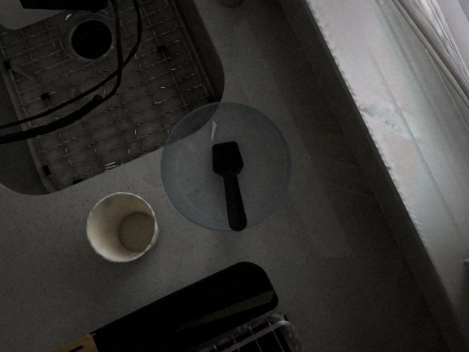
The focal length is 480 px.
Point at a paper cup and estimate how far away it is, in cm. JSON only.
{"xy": [131, 221], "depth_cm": 71.1}
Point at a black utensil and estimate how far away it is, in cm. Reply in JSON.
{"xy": [232, 158], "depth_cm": 72.6}
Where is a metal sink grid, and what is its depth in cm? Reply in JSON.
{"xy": [161, 50], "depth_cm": 99.3}
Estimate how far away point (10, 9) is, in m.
0.91
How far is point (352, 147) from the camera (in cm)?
73.4
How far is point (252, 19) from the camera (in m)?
0.77
